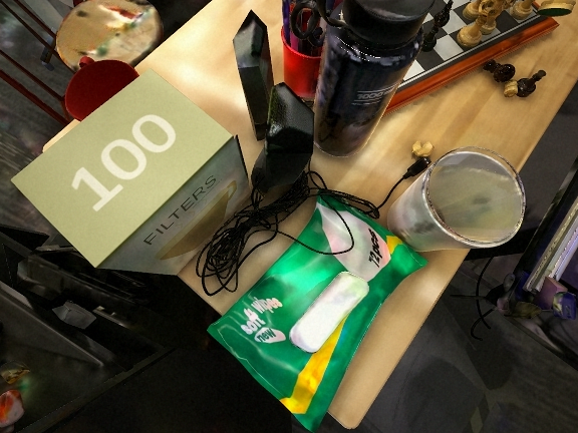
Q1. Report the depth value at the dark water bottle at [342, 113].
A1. 11.8 in.

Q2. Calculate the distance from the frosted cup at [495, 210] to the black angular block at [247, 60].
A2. 11.8 in.

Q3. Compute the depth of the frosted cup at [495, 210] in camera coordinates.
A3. 11.2 in.

